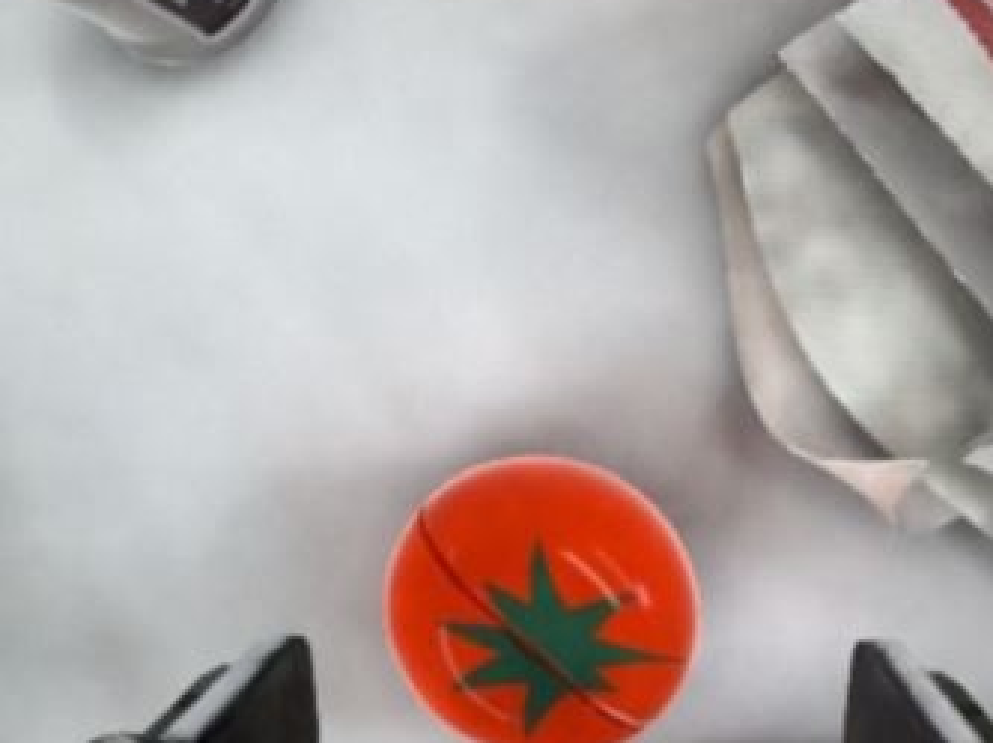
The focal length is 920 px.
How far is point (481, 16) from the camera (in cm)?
17.2
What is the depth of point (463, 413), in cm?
19.1
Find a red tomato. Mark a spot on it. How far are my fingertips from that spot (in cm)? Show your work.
Where the fingertips would meet: pixel (581, 671), depth ≈ 14.3 cm
Red tomato: pixel (568, 601), depth ≈ 15.6 cm
Forward = object depth - fingertip depth = 15.6 - 14.3 = 1.3 cm
Right of the fingertips ≈ -0.3 cm
Down from the fingertips ≈ -0.9 cm
Total distance = √(forward² + right² + down²) = √(1.3² + (-0.3)² + (-0.9)²) = 1.6 cm
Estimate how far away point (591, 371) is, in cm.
18.9
